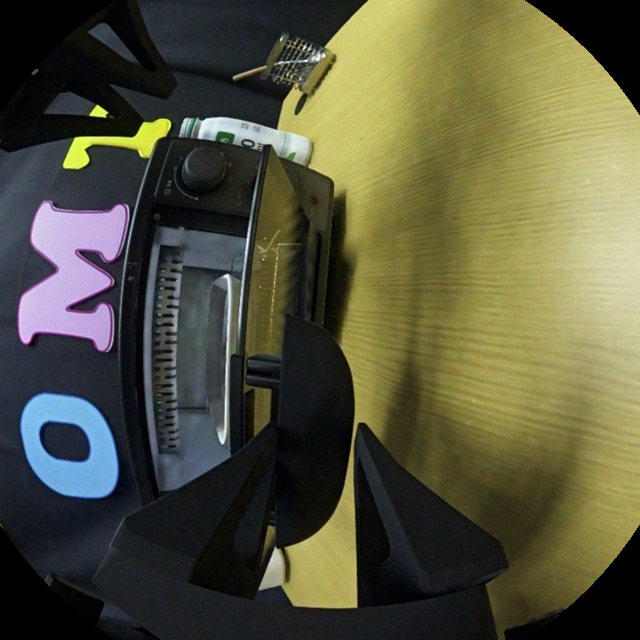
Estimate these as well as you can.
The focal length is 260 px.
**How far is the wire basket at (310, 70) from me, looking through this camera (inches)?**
About 13.9 inches from the camera.

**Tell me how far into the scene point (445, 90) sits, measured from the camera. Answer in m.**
0.133 metres from the camera.

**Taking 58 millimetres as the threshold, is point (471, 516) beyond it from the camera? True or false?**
true

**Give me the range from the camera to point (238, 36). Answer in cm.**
Roughly 47.3 centimetres.

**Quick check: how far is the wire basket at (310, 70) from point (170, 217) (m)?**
approx 0.464 metres

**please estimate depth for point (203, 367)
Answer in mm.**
Its depth is about 413 millimetres.

